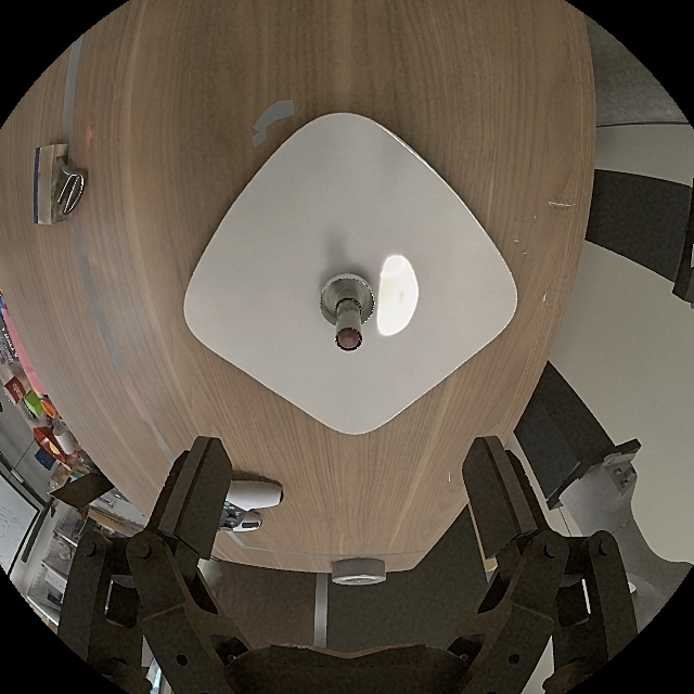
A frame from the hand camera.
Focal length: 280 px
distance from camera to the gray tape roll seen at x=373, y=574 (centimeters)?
52.4
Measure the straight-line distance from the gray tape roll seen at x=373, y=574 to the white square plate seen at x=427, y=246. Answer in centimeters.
70.4
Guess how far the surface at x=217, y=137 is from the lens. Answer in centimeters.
14.5
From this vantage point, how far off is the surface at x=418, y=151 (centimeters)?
15.5
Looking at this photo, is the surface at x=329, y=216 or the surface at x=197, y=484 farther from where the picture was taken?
surface at x=329, y=216
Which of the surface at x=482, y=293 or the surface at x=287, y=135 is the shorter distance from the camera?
surface at x=287, y=135
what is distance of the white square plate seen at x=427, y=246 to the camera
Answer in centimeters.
18.4
